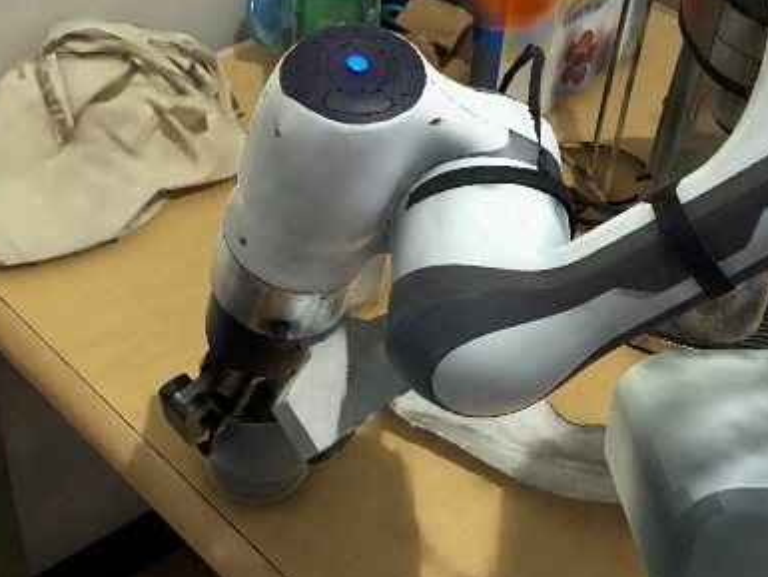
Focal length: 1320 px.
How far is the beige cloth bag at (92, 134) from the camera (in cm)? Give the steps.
Real size ≈ 19.8 cm
Edge pixels: (46, 31), (135, 230)
Size in the image = √((135 − 46)² + (230 − 31)²) = 218 px
Depth = focal length × real size / size in the image = 1320 × 19.8 / 218 = 119.9 cm
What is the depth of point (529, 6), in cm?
122.1
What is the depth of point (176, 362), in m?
1.103
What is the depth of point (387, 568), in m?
0.949
